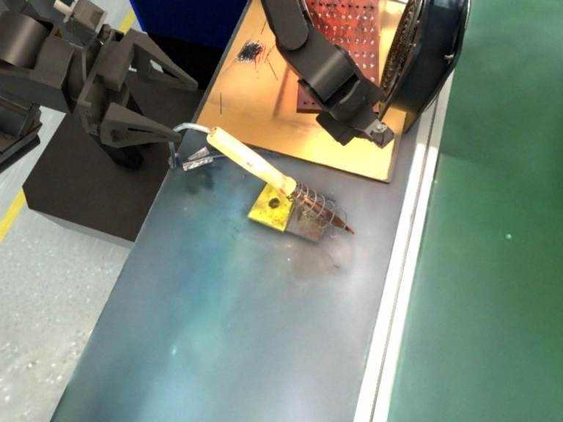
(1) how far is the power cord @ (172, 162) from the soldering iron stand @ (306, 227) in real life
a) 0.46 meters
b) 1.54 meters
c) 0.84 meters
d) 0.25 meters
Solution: d
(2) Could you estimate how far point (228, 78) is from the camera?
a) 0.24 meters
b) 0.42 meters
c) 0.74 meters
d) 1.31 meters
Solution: c
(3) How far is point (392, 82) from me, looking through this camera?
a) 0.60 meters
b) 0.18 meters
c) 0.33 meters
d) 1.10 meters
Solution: a
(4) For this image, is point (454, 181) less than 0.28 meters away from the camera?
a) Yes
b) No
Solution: b
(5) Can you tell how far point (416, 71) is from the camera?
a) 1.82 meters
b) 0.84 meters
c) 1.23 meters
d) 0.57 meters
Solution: d
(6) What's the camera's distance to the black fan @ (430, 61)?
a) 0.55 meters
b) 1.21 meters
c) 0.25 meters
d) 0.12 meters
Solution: a
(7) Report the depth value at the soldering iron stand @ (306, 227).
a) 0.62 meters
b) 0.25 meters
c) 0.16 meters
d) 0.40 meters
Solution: a
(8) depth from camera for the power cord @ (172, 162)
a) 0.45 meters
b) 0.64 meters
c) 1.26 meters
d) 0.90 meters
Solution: b
